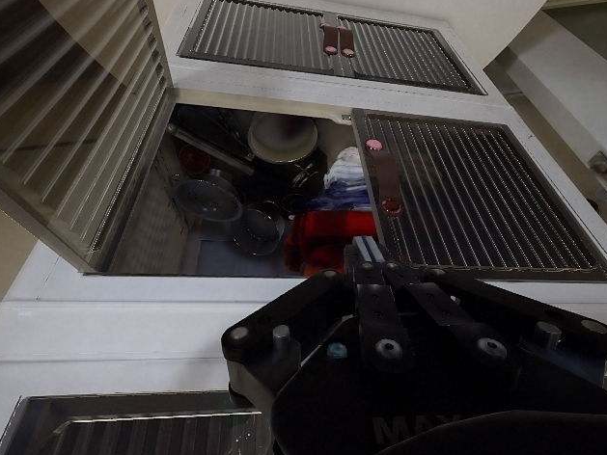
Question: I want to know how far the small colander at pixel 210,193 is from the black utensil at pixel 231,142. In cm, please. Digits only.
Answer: 11

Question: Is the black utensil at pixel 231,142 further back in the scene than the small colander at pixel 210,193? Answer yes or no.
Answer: no

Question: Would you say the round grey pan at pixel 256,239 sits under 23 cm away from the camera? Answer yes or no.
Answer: no

